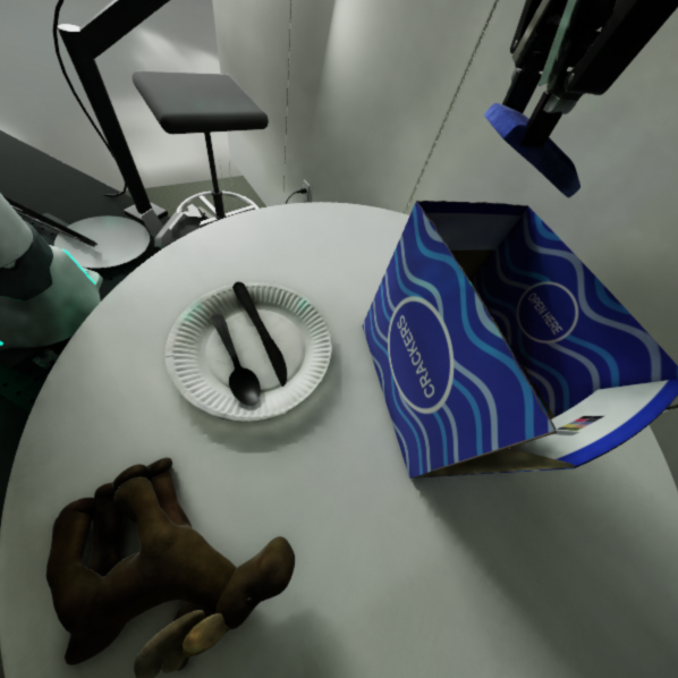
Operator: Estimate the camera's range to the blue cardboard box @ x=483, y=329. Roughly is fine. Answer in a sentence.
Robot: I'd estimate 9 in.
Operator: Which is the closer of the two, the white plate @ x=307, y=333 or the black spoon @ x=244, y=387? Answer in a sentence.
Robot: It's the black spoon.
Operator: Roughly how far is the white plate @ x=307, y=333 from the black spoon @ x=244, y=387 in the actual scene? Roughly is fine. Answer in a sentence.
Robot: It's about 5 in.
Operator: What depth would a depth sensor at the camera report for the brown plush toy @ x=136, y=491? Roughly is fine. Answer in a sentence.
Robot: The brown plush toy @ x=136, y=491 sits about 11 in away.
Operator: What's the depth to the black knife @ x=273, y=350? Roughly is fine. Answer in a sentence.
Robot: I'd estimate 17 in.
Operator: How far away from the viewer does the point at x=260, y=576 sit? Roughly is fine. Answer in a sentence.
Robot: The point at x=260, y=576 sits about 10 in away.
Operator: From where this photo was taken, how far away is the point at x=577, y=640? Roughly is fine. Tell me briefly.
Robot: Roughly 12 in from the viewpoint.
